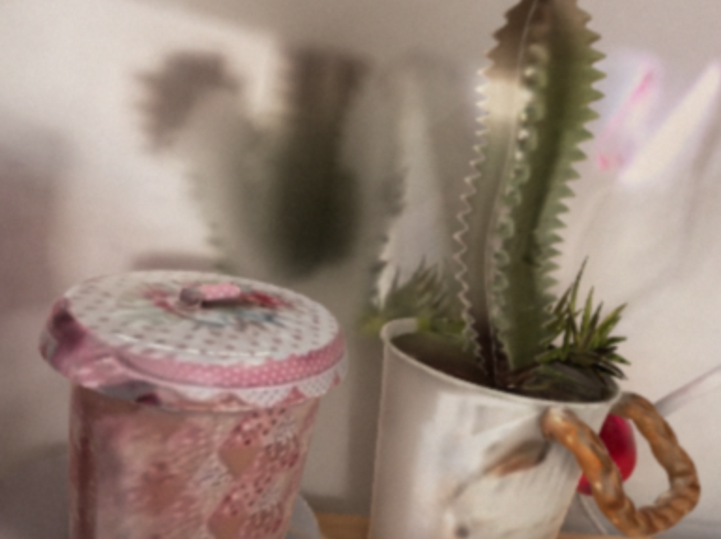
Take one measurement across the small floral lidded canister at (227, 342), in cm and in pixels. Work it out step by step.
Real size ≈ 10.9 cm
Opposite edges: (41, 331), (346, 350)
Size in pixels = sqrt((346 - 41)^2 + (350 - 331)^2) = 306 px
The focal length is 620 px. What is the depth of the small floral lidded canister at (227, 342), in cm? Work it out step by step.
Depth = focal length * real size / size in pixels = 620 * 10.9 / 306 = 22.1 cm
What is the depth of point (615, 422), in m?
0.314
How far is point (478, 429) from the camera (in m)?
0.259
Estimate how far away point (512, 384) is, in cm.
28.2
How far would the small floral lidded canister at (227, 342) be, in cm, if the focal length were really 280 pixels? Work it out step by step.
Depth = focal length * real size / size in pixels = 280 * 10.9 / 306 = 10.0 cm
